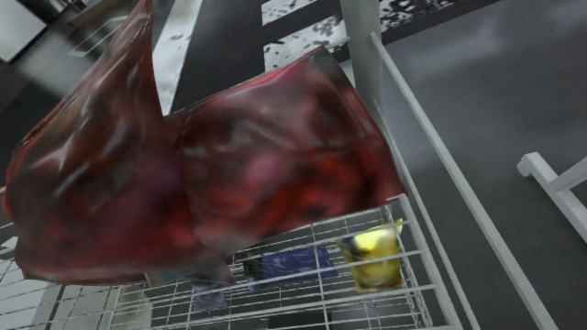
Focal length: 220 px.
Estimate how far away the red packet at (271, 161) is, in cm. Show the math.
True size ≈ 15.1 cm
Endpoints: (187, 199), (373, 117)
Size in pixels = √((373 − 187)² + (199 − 117)²) = 203 px
Distance = focal length × true size / size in pixels = 220 × 15.1 / 203 = 16.4 cm
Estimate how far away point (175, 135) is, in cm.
16.0
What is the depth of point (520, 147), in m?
0.748
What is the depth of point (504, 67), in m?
0.910
